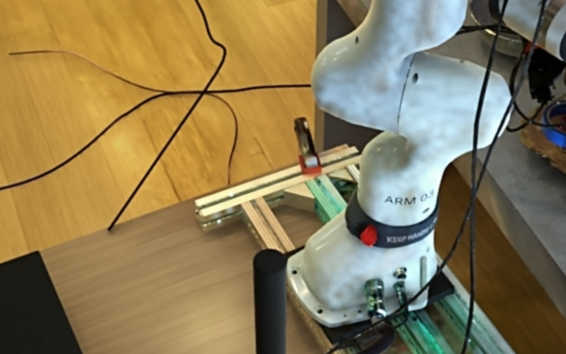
* **the surface at (61, 113) camera distance:** 3.0 m
* **measured depth of the surface at (350, 191):** 1.7 m
* **the surface at (292, 212) distance to camera:** 1.7 m
* **depth reading for the surface at (337, 50):** 1.3 m
* **the surface at (460, 247) depth from viewpoint:** 2.7 m
* **range to the surface at (73, 149):** 2.9 m
* **measured distance the surface at (460, 247) to the surface at (337, 50):** 1.5 m
* **the surface at (448, 73) camera distance:** 1.3 m
